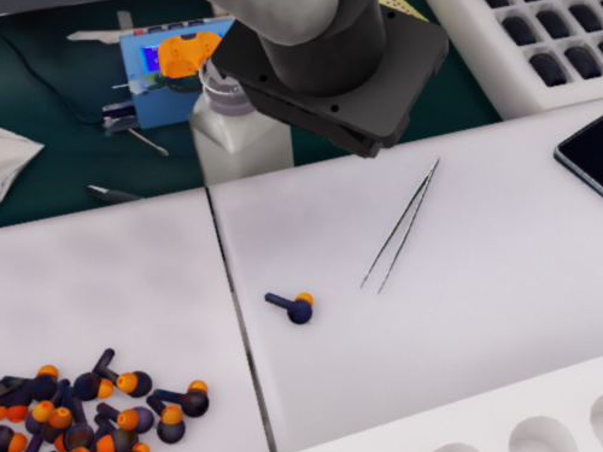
The camera is separated from the small orange-tipped plug at <17, 412> by 17.4 inches.
The camera's distance to the point at <431, 280> comes out to 19.5 inches.
The photo places the point at <567, 154> at a depth of 21.6 inches.
Along the camera's viewing axis, the point at <279, 116> is 15.0 inches out.
